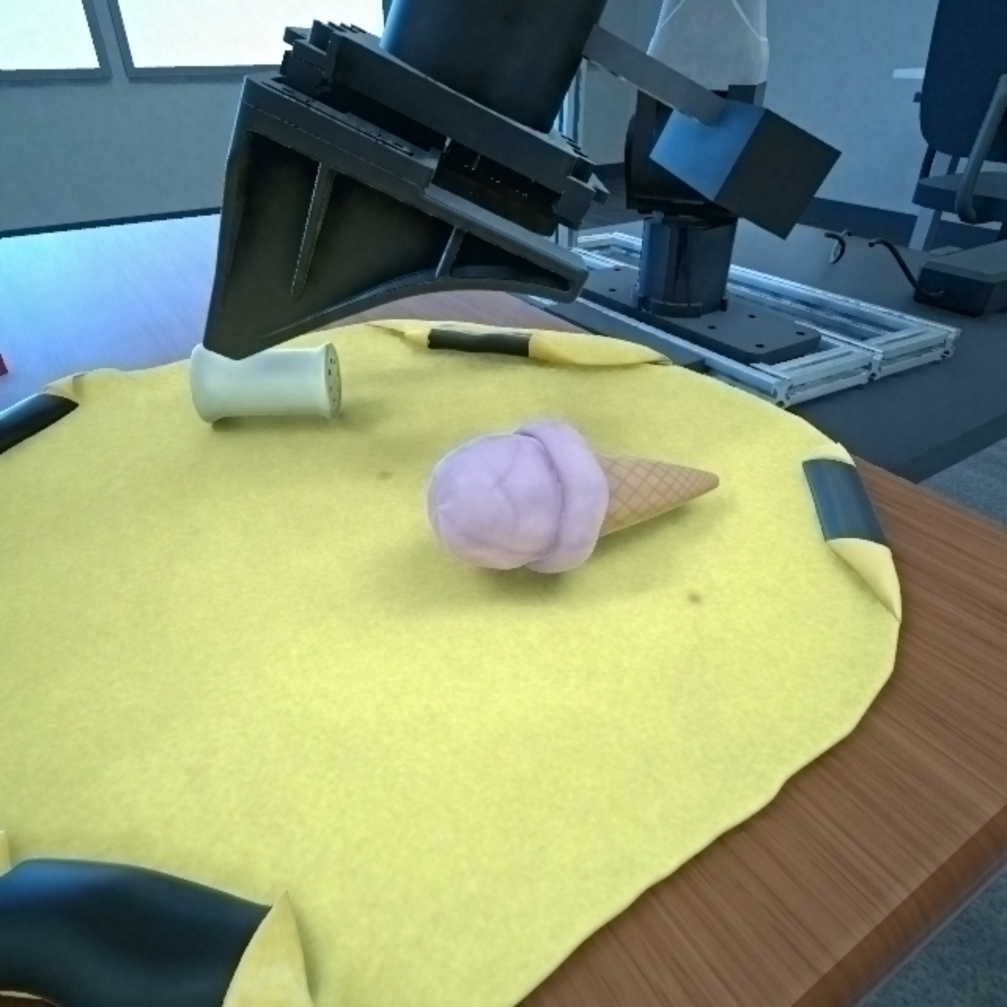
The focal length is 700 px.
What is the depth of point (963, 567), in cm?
20.1
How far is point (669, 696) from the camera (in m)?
0.159
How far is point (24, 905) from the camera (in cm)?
11.4
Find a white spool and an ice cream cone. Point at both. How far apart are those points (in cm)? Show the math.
White spool: at (208, 378), depth ≈ 25.5 cm
Ice cream cone: at (542, 475), depth ≈ 17.1 cm
Gap across the image ≈ 12.3 cm
Depth gap = 25.5 - 17.1 = 8.4 cm
Distance = √(gap across the image² + depth gap²) = √(12.3² + 8.4²) = 14.9 cm
